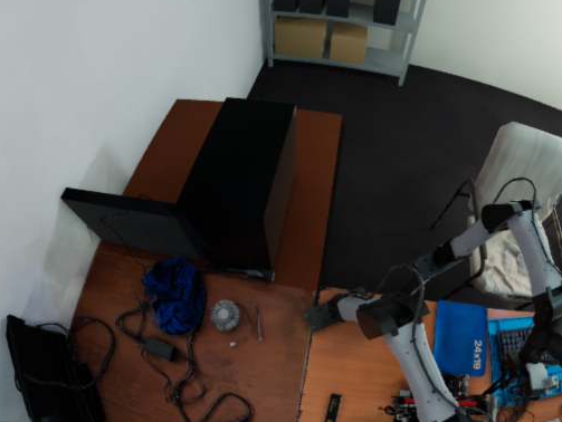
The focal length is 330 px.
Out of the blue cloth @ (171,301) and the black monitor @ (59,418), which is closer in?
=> the black monitor
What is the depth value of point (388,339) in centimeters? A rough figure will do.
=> 48 centimeters
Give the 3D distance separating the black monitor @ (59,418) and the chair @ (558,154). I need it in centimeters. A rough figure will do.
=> 204 centimeters
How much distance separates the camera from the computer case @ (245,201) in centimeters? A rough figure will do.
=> 75 centimeters
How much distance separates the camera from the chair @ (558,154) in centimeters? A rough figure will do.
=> 106 centimeters
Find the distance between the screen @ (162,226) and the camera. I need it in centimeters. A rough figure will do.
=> 84 centimeters
